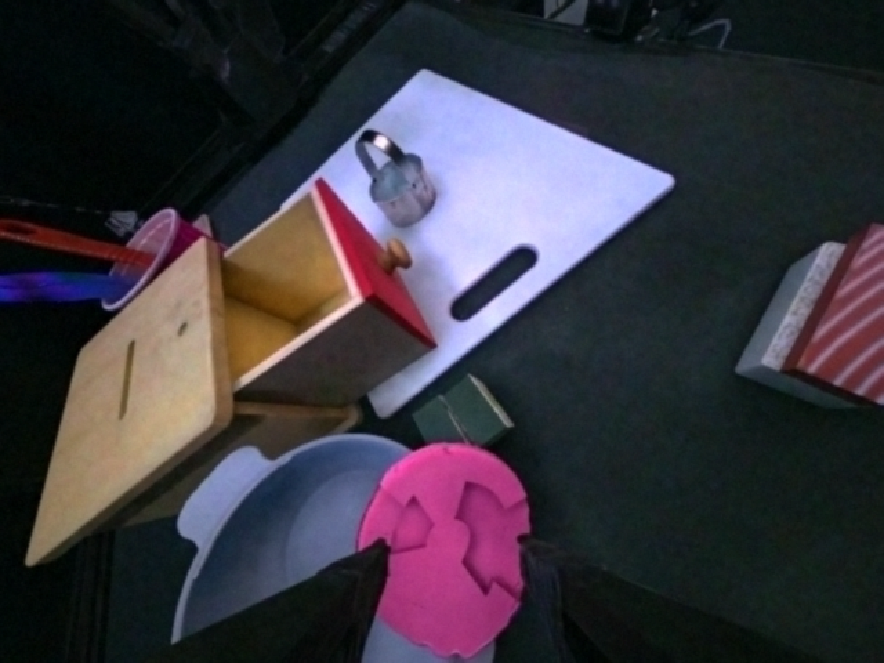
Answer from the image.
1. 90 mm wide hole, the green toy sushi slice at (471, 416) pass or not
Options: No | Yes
Yes
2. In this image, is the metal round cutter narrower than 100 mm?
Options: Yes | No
Yes
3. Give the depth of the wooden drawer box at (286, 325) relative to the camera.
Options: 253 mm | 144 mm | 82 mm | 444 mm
253 mm
